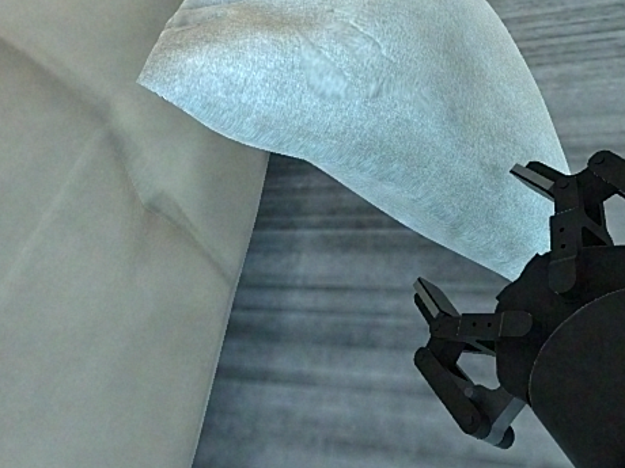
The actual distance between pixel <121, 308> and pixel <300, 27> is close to 8.0 inches.
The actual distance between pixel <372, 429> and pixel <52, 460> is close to 10.0 inches.
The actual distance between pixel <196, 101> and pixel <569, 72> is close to 23.2 inches.
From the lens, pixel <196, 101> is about 6.4 inches away.
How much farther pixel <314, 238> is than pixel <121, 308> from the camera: 9.6 inches.
